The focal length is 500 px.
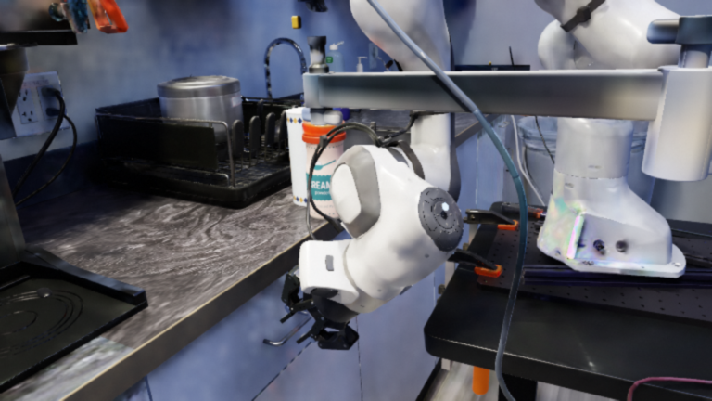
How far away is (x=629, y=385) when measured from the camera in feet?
1.957

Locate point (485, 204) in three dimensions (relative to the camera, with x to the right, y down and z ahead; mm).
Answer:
(519, 17, 1992)

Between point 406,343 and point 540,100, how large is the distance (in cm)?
115.5

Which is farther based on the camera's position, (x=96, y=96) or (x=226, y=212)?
(x=96, y=96)

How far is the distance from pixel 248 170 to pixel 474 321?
25.39 inches

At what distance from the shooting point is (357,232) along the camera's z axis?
574 mm

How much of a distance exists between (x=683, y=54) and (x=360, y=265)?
40.2 centimetres

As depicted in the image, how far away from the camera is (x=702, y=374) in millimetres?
600

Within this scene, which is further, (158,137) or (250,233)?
(158,137)

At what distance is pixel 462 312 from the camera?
2.456 ft

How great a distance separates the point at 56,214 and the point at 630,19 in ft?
3.352

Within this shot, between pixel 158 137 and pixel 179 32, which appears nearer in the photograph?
pixel 158 137

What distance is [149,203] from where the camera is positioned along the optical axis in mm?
999

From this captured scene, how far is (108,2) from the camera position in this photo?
0.476m

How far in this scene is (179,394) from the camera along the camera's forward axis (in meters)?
0.620

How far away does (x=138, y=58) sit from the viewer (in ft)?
3.977

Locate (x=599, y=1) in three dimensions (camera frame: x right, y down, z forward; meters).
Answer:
(0.324, -0.265, 0.660)
